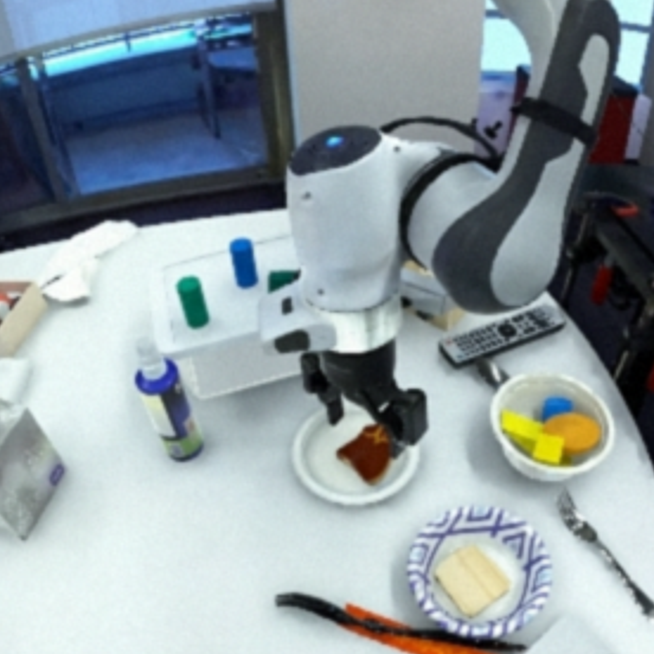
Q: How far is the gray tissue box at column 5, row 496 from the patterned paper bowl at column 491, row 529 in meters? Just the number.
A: 0.553
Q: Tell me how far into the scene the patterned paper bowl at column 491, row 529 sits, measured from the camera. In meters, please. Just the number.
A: 0.569
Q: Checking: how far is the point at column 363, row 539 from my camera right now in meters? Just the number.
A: 0.594
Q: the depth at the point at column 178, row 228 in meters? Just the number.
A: 1.097
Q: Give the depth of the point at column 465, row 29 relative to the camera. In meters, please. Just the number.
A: 1.872
